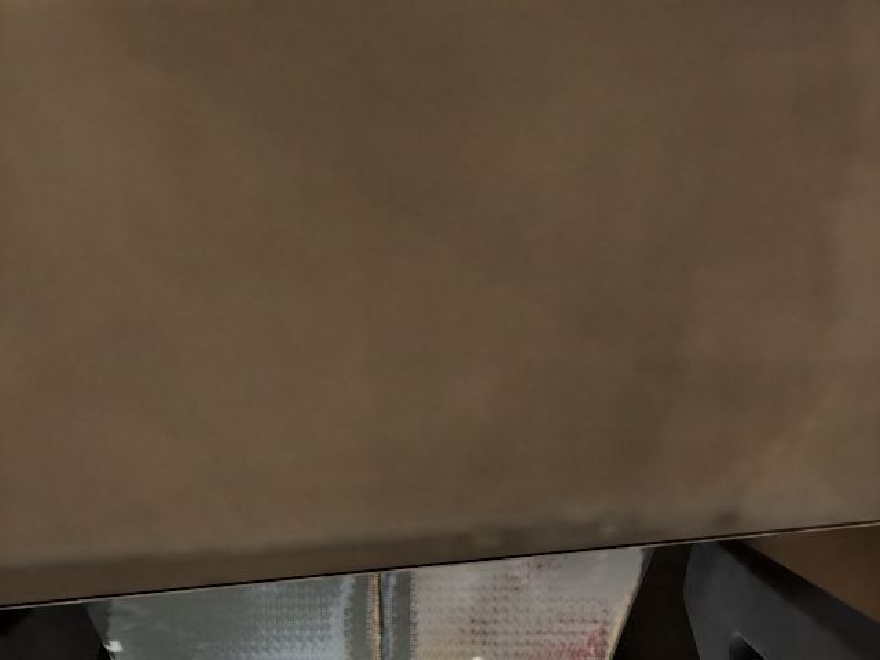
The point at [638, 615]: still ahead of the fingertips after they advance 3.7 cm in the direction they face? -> no
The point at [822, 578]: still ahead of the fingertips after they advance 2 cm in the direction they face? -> no
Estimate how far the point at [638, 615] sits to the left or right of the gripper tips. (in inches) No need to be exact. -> right by 2 in
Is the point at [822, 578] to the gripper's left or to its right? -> right
